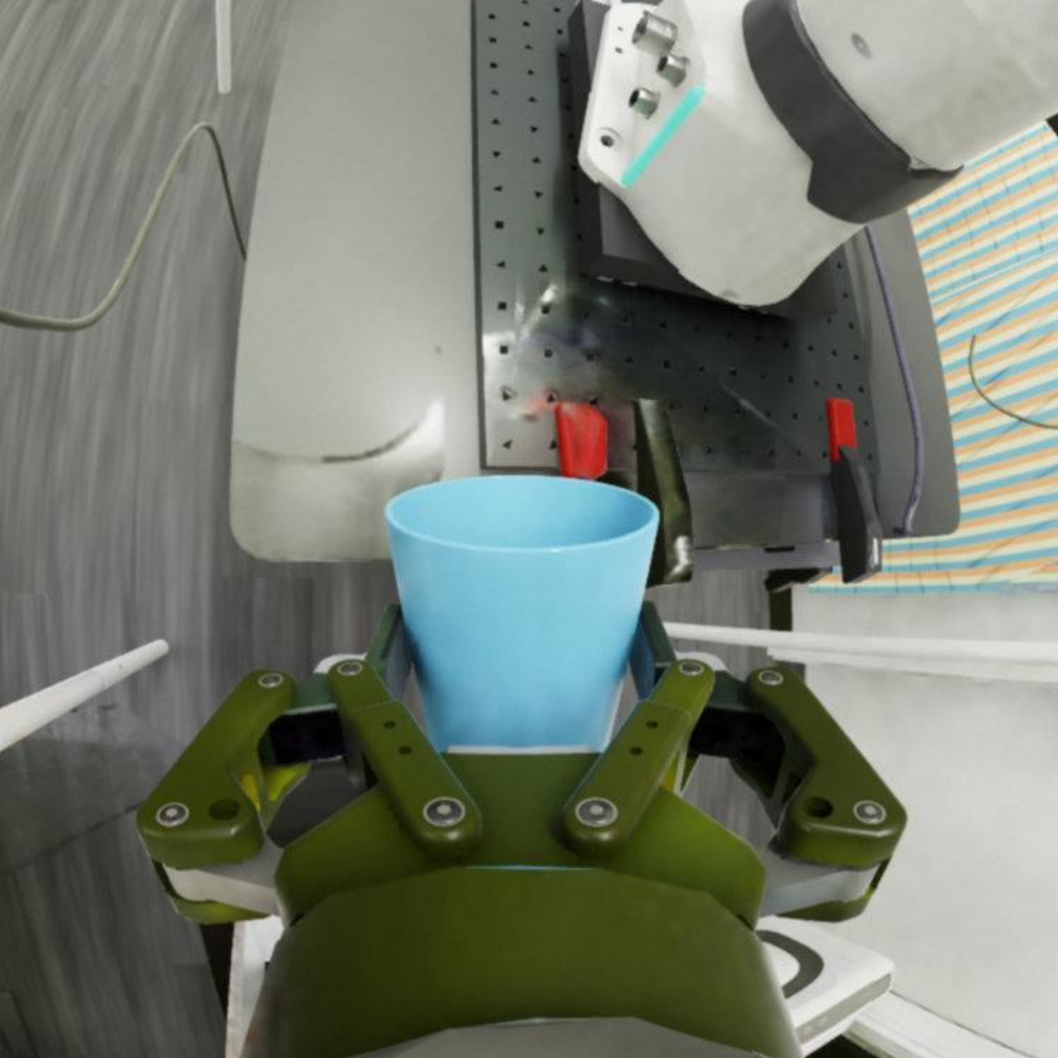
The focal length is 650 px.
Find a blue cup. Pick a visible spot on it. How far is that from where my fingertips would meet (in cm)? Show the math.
Where the fingertips would meet: pixel (520, 621), depth ≈ 20.0 cm
Blue cup: pixel (497, 654), depth ≈ 15.7 cm
Forward = object depth - fingertip depth = 15.7 - 20.0 = -4.3 cm
Right of the fingertips ≈ -0.6 cm
Down from the fingertips ≈ -0.1 cm
Total distance = sqrt(forward^2 + right^2 + down^2) = sqrt((-4.3)^2 + (-0.6)^2 + (-0.1)^2) = 4.3 cm
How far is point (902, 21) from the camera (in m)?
0.163
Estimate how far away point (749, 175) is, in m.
0.264
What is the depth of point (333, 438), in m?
0.313
